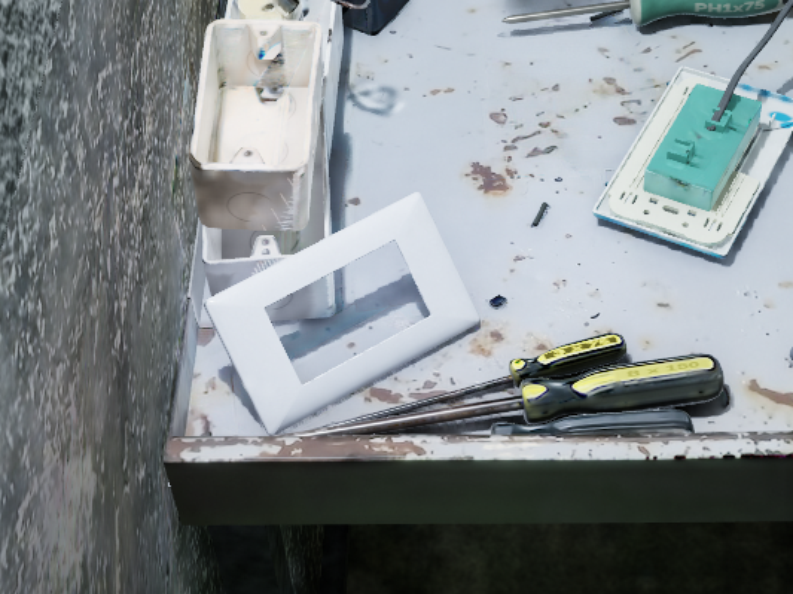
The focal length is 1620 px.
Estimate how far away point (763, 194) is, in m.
0.825
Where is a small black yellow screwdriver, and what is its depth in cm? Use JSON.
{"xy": [569, 361], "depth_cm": 75.0}
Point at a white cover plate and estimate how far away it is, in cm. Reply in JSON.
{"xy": [246, 334], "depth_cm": 74.5}
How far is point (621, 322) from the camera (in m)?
0.779
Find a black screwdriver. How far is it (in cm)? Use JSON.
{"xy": [597, 428], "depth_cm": 71.3}
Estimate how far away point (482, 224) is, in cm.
83.1
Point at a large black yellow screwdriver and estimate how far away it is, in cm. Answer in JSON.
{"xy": [534, 399], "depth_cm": 72.9}
